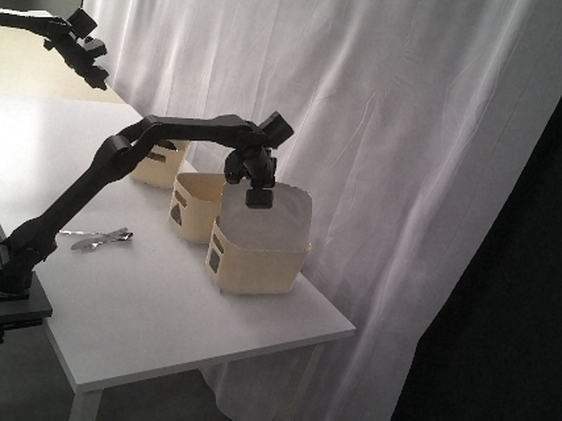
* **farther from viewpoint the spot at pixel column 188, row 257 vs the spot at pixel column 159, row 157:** the spot at pixel column 159, row 157
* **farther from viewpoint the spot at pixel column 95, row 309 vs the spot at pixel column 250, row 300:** the spot at pixel column 250, row 300
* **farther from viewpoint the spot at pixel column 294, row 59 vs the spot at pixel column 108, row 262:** the spot at pixel column 294, row 59
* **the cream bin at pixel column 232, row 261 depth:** 1.51m
